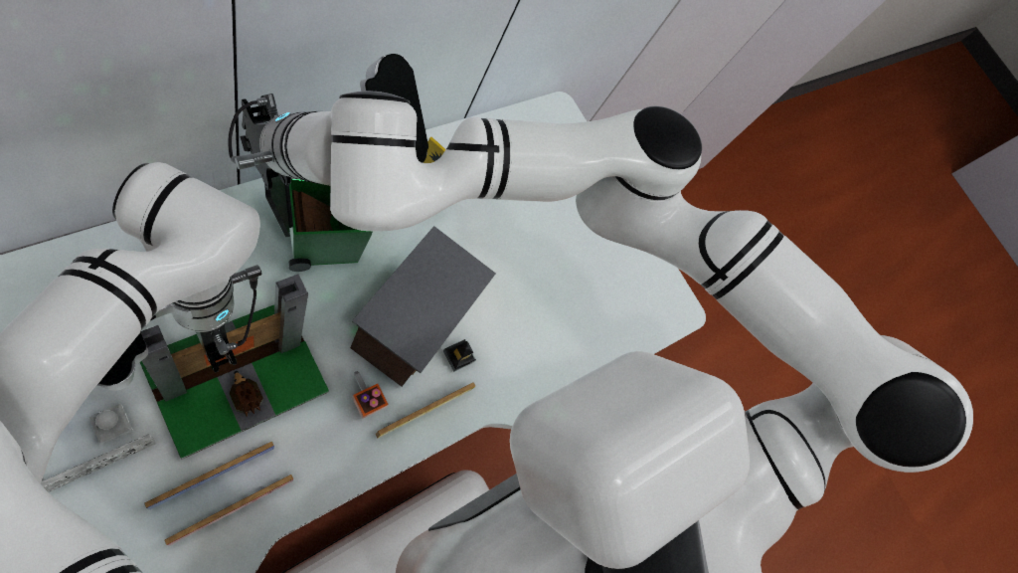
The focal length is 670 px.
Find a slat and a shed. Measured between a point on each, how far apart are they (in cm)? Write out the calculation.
Slat: pixel (387, 430), depth ≈ 88.1 cm
Shed: pixel (386, 333), depth ≈ 82.7 cm
Difference across the image ≈ 13.1 cm
Depth difference = 88.1 − 82.7 = 5.4 cm
Straight-line distance = √(difference across the image² + depth difference²) = √(13.1² + 5.4²) = 14.2 cm
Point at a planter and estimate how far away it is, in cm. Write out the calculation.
Position in the image: (365, 398)
Opposite edges: (355, 372), (375, 412)
Span in pixels = √((375 − 355)² + (412 − 372)²) = 45 px
Real span ≈ 6.1 cm
Distance = focal length × real span / span in pixels = 670 × 6.1 / 45 = 90.8 cm
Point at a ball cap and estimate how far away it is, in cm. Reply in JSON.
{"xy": [112, 423], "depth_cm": 77.1}
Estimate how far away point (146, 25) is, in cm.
62.3
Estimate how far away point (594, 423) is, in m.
0.349
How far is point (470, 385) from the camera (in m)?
0.941
